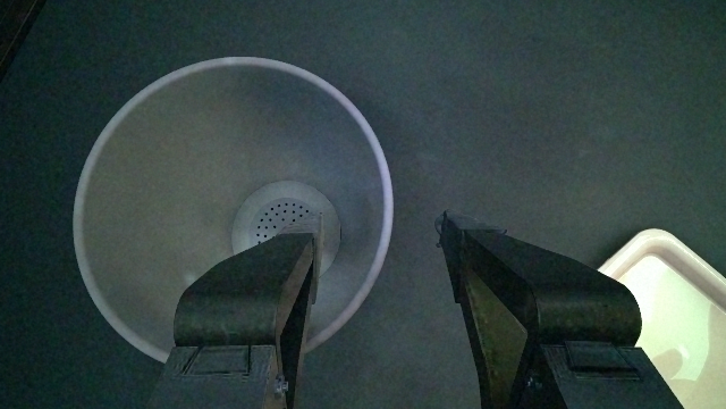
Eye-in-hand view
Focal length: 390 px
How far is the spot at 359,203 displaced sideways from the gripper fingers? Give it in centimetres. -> It comes to 0.9 cm left.
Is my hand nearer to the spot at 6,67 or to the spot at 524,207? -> The answer is the spot at 524,207.
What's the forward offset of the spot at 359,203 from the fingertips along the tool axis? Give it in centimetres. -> Around 6.4 cm to go.
